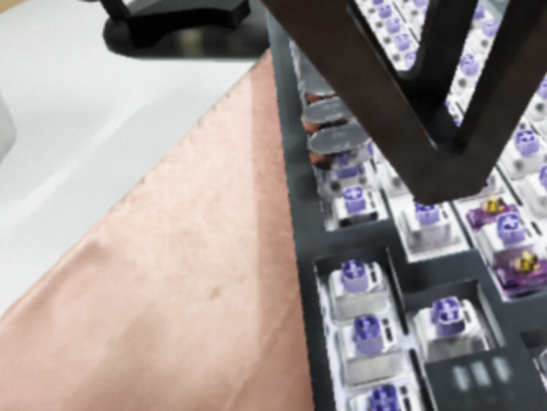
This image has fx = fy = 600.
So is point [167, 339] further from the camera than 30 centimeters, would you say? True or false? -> False.
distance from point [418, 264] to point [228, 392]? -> Somewhere around 6.0 centimeters.
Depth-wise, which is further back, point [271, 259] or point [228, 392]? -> Point [271, 259] is farther.
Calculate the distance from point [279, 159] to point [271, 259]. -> About 5.8 centimeters.
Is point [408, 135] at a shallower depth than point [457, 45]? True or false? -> True.
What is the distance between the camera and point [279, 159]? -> Maybe 24.4 centimeters.
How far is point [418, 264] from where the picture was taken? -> Around 15.4 centimeters.
